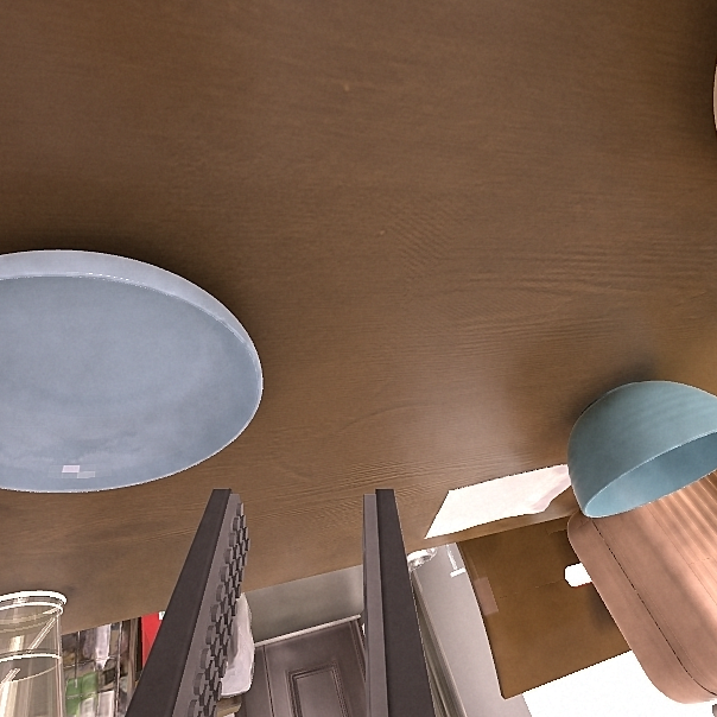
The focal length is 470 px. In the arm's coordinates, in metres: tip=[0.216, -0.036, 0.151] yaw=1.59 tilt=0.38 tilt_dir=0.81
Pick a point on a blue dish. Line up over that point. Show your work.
Blue dish: pixel (86, 336)
Spot straight below the gripper: (246, 254)
Offset right in the image: about -0.071 m
Offset up in the image: about -0.025 m
Image right, in the arm's axes = (cos(yaw), sin(yaw)) = (cos(1.59), sin(1.59)) = (-0.019, 1.000)
Image up, in the arm's axes = (-sin(yaw), cos(yaw)) = (-1.000, -0.019)
Move = offset right * image right + offset up * image up = -0.071 * (-0.019, 1.000) + (-0.025) * (-1.000, -0.019) = (0.026, -0.071) m
Target = tip + move = (0.216, -0.036) + (0.026, -0.071) = (0.242, -0.107) m
Distance to move = sqrt(0.026^2 + (-0.071)^2) = 0.076 m
Lined up to begin with (within 0.02 m)? 0.076 >= 0.02, so no
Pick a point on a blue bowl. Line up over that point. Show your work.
Blue bowl: pixel (617, 441)
Spot straight below the gripper: (246, 254)
Offset right in the image: about 0.234 m
Offset up in the image: about -0.186 m
Image right, in the arm's axes = (cos(yaw), sin(yaw)) = (cos(1.59), sin(1.59)) = (-0.019, 1.000)
Image up, in the arm's axes = (-sin(yaw), cos(yaw)) = (-1.000, -0.019)
Move = offset right * image right + offset up * image up = 0.234 * (-0.019, 1.000) + (-0.186) * (-1.000, -0.019) = (0.182, 0.238) m
Target = tip + move = (0.216, -0.036) + (0.182, 0.238) = (0.398, 0.202) m
Distance to move = sqrt(0.182^2 + 0.238^2) = 0.300 m
Lined up to begin with (within 0.02 m)? 0.300 >= 0.02, so no
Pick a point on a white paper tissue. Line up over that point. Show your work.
White paper tissue: pixel (493, 500)
Spot straight below the gripper: (246, 254)
Offset right in the image: about 0.208 m
Offset up in the image: about -0.383 m
Image right, in the arm's axes = (cos(yaw), sin(yaw)) = (cos(1.59), sin(1.59)) = (-0.019, 1.000)
Image up, in the arm's axes = (-sin(yaw), cos(yaw)) = (-1.000, -0.019)
Move = offset right * image right + offset up * image up = 0.208 * (-0.019, 1.000) + (-0.383) * (-1.000, -0.019) = (0.379, 0.215) m
Target = tip + move = (0.216, -0.036) + (0.379, 0.215) = (0.595, 0.179) m
Distance to move = sqrt(0.379^2 + 0.215^2) = 0.436 m
Lined up to begin with (within 0.02 m)? 0.436 >= 0.02, so no
